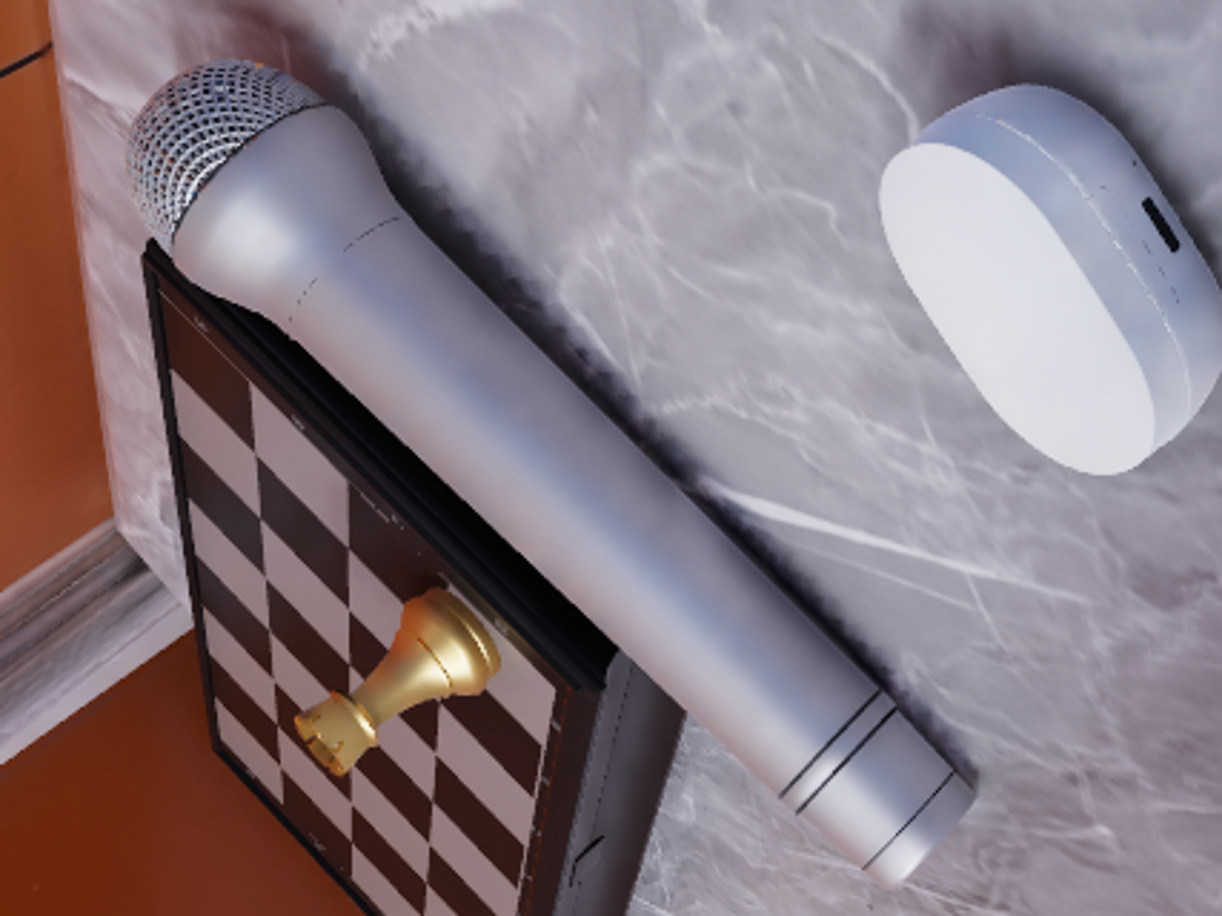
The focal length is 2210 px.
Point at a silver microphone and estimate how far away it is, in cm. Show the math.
Pixel: (473, 396)
Edge pixels: (226, 156), (926, 857)
Size in the image = √((926 - 226)² + (857 - 156)²) = 991 px
True size ≈ 21.3 cm
Depth = focal length · true size / size in the image = 2210 · 21.3 / 991 = 47.5 cm
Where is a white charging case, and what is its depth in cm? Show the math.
Pixel: (994, 196)
Edge pixels: (950, 111), (1169, 440)
Size in the image = √((1169 - 950)² + (440 - 111)²) = 395 px
True size ≈ 5.8 cm
Depth = focal length · true size / size in the image = 2210 · 5.8 / 395 = 32.5 cm
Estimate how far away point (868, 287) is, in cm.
39.9
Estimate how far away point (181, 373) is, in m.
0.564
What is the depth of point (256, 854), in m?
0.912
